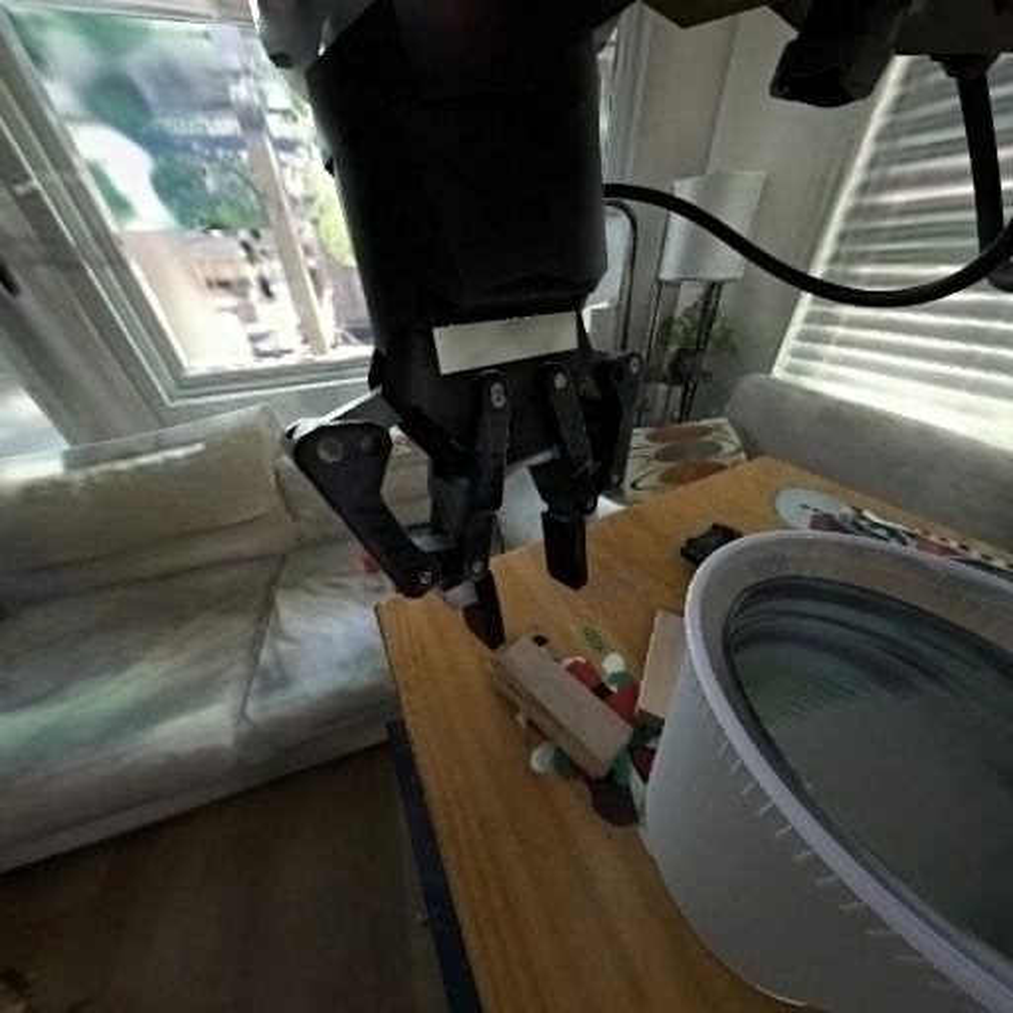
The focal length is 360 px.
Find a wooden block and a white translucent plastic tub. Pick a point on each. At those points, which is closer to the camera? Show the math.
Wooden block: at (596, 723), depth ≈ 18.3 cm
White translucent plastic tub: at (721, 816), depth ≈ 9.7 cm
Compare the depths: 9.7 < 18.3
Answer: white translucent plastic tub
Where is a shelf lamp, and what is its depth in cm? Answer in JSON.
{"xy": [687, 238], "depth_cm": 141.4}
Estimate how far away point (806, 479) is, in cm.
42.0
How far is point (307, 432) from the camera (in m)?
0.084
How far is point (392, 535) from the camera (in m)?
0.102
